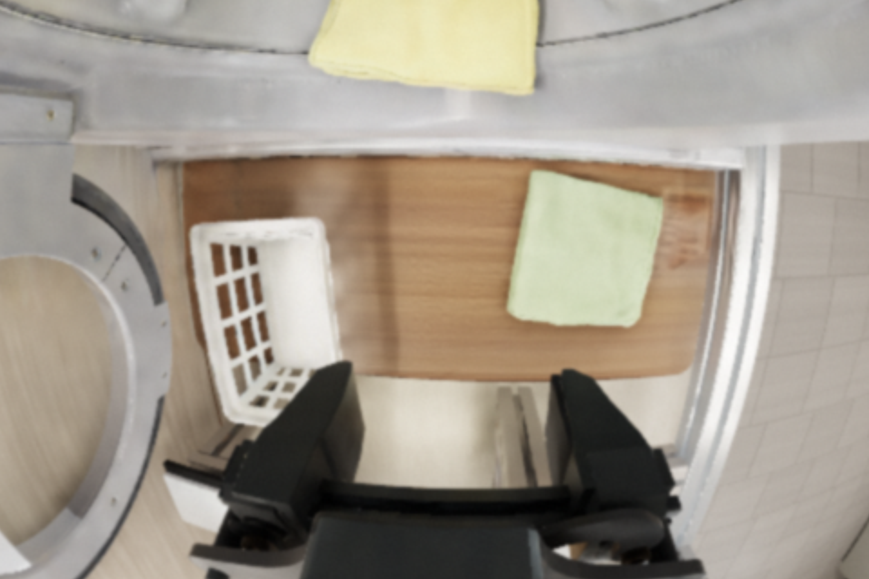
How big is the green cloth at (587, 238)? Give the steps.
Physical size ≈ 10.6 cm
Opposite edges: (572, 325), (598, 183)
Size in pixels = √((598 − 572)² + (325 − 183)²) = 144 px
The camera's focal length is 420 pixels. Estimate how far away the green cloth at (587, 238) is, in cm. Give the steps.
Depth = focal length × physical size / size in pixels = 420 × 10.6 / 144 = 30.9 cm
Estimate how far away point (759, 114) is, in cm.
11.4
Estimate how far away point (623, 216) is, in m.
0.292
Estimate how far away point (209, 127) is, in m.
0.173
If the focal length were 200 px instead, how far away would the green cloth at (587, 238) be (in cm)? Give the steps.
Depth = focal length × physical size / size in pixels = 200 × 10.6 / 144 = 14.7 cm
